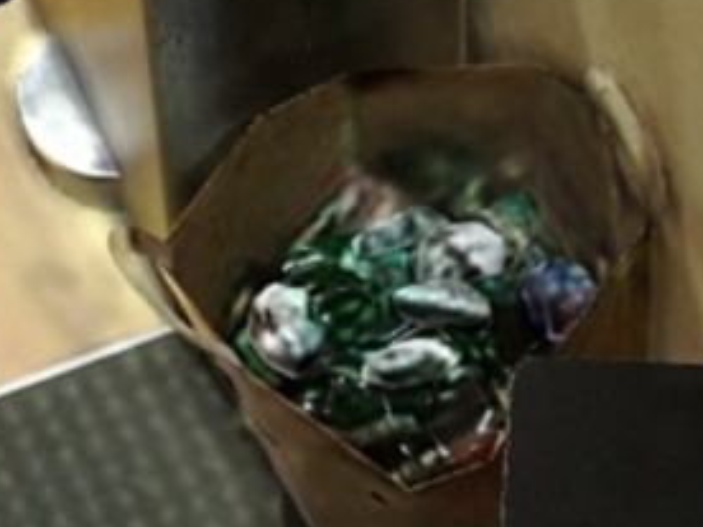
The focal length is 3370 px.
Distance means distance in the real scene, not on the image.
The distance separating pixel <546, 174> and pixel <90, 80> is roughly 0.43 meters.
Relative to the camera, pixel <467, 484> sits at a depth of 2.40 meters.
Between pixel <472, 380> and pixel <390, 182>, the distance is 0.17 meters.
